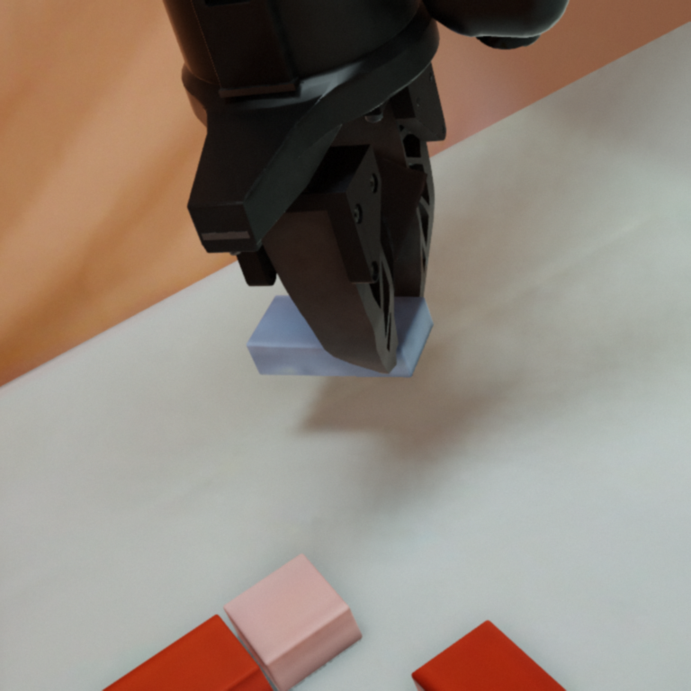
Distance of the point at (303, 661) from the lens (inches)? 14.0 inches
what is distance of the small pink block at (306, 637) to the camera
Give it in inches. 13.9 inches
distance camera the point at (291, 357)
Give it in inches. 16.2 inches
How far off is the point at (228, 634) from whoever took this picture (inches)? 14.2 inches
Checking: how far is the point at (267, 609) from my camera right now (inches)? 14.3 inches
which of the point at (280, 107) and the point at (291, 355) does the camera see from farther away the point at (291, 355)
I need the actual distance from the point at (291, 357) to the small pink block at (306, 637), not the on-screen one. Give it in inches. 3.9 inches
